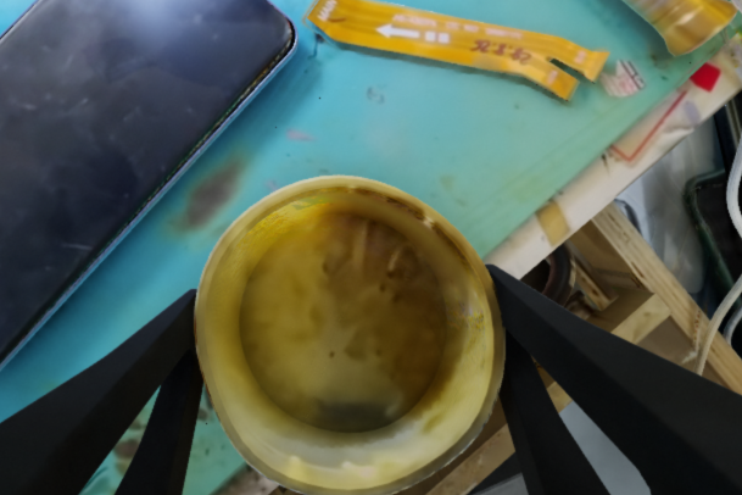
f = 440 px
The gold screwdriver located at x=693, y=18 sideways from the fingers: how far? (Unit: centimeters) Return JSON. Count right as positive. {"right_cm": 11.4}
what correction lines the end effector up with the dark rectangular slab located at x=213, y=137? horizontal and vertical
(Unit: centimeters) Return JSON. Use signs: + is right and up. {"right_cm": -4.1, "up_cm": 2.3}
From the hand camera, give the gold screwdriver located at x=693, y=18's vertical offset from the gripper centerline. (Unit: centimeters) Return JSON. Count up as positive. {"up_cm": 5.8}
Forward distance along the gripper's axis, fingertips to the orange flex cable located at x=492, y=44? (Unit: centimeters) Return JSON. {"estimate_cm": 7.4}
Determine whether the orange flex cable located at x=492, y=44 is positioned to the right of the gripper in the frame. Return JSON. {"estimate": true}
